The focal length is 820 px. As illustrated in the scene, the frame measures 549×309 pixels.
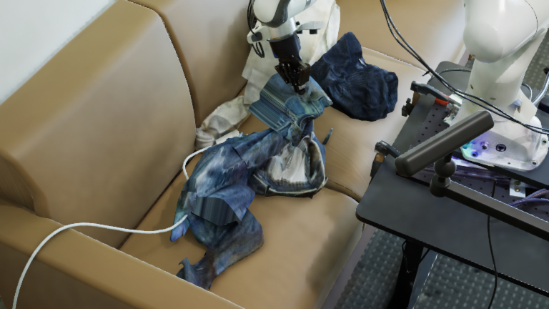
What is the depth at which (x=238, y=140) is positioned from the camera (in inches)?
85.62

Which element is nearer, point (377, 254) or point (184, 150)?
point (184, 150)

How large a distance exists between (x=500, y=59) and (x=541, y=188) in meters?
0.37

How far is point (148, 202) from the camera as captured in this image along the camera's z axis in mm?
2228

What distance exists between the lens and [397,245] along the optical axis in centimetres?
267.5

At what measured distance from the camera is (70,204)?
6.257 feet

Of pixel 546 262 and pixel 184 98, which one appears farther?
pixel 184 98

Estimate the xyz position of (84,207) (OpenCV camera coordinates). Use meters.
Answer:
(-0.451, 0.126, 1.950)

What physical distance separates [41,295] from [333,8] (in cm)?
118.2

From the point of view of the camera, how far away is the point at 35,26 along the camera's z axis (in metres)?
1.91

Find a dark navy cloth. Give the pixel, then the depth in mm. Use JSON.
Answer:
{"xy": [365, 82], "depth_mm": 2426}

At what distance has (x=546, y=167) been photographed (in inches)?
72.84

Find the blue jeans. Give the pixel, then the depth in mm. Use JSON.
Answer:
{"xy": [229, 227], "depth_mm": 2054}

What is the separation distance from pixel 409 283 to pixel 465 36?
0.95 m

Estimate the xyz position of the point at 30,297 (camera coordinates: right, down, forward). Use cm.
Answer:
(-58.4, 34.3, 196.5)

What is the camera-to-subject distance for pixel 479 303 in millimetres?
2532

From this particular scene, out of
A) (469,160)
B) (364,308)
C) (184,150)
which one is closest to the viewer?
(469,160)

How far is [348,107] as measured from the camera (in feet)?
7.87

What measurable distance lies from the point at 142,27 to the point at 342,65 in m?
0.66
